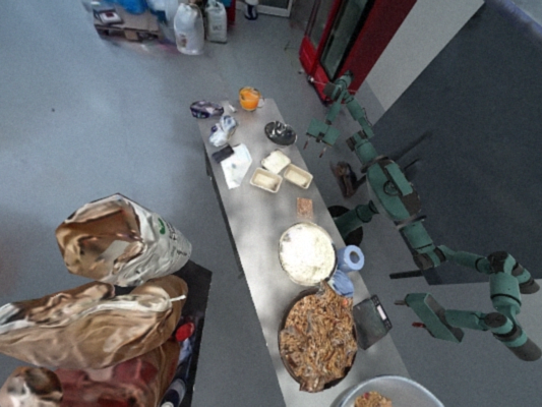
Query: I wonder if the white food mixture seen at <314, 264> is further away from the camera than the surface at <316, 199>. Write 1 for yes and 0 for no.
Result: 0
Query: Depth estimate for the surface at <28, 397>, please. [inches] Use a full sentence.
Result: Seen from the camera, the surface at <28, 397> lies at a depth of 18.8 inches.
Query: Are the camera and the brown paper sack seen at <72, 322> separated by more than 19 inches? Write 1 for yes and 0 for no.
Result: 1
Query: In this picture, how far from the camera is the filled snack bag seen at <332, 301>, in inches? Use a full sentence.
Result: From where the picture was taken, the filled snack bag seen at <332, 301> is about 31.5 inches away.
Query: Where along the depth axis is the surface at <295, 210>, counting from the camera, in inches? Use a full sentence.
Result: The surface at <295, 210> appears at a camera distance of 48.0 inches.
